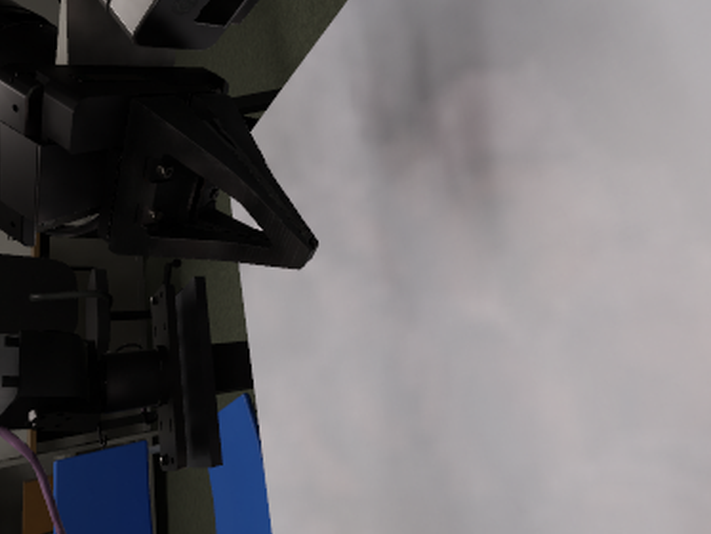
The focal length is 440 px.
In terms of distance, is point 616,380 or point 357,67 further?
point 357,67

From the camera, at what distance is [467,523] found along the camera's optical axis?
216 millimetres

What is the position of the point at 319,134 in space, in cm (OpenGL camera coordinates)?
(-2.7, 9.9, -33.0)

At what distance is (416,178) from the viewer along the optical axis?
24.8 centimetres

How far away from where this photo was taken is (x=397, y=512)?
256mm

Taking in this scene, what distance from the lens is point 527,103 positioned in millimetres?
192

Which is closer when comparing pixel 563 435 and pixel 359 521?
pixel 563 435

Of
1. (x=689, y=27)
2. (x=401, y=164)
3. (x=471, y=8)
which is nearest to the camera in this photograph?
(x=689, y=27)

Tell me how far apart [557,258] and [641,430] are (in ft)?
0.23

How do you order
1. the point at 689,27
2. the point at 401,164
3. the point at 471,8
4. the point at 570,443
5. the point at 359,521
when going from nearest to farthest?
the point at 689,27 → the point at 570,443 → the point at 471,8 → the point at 401,164 → the point at 359,521

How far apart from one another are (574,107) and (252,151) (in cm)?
13.4

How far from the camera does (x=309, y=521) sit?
1.084 feet

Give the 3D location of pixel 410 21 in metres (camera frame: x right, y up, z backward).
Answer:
(0.032, 0.142, -0.253)

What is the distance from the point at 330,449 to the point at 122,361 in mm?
274

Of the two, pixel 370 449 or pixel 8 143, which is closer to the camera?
pixel 8 143

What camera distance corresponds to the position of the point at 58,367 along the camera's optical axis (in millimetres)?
416

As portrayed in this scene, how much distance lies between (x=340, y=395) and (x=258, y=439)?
0.77 metres

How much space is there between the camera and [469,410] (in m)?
0.22

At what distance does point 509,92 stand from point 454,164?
0.141 feet

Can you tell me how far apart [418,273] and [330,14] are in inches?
58.87

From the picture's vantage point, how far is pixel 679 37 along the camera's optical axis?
0.14 metres

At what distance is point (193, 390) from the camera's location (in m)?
0.52

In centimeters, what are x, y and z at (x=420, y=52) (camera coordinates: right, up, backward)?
(3.7, 12.1, -24.6)
